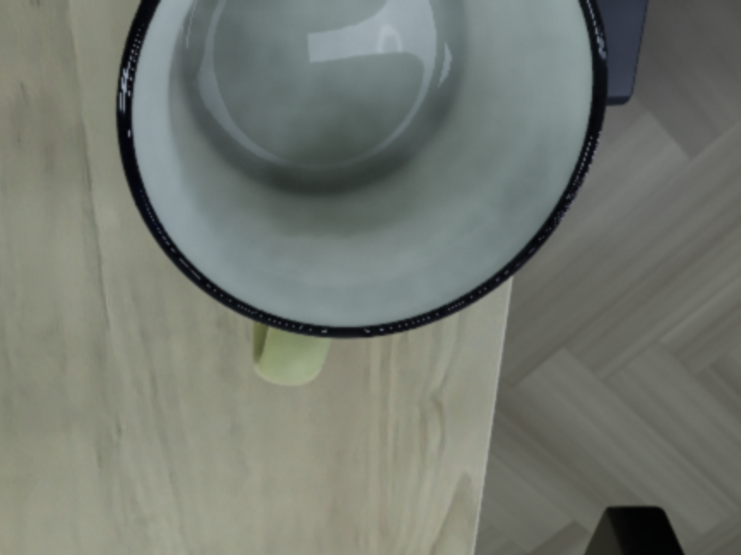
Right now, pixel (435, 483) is 212 mm from the gripper tips.
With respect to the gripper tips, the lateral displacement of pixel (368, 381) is 39 mm to the right.
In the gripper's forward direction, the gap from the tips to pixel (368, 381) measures 131 mm.
